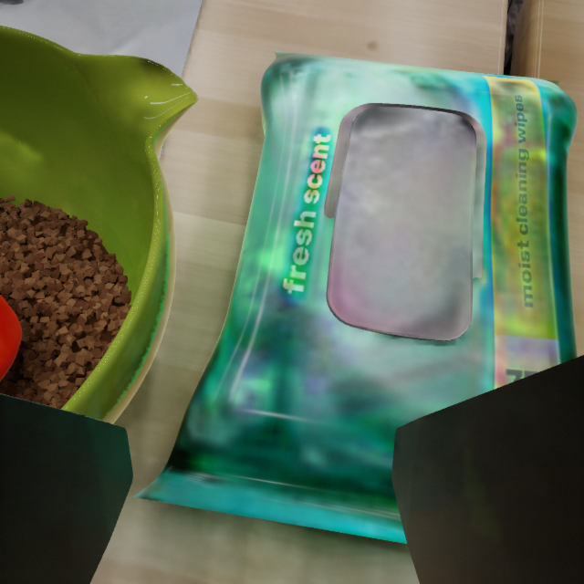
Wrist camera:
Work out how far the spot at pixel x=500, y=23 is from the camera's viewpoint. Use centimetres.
Roughly 33.3 centimetres.
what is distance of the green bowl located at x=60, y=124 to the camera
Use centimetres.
It's about 22.9 centimetres away.
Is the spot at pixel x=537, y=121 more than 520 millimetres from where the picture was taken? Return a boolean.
False
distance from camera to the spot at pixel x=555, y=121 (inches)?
The depth is 9.5 inches.
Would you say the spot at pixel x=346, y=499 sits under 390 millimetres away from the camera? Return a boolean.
True
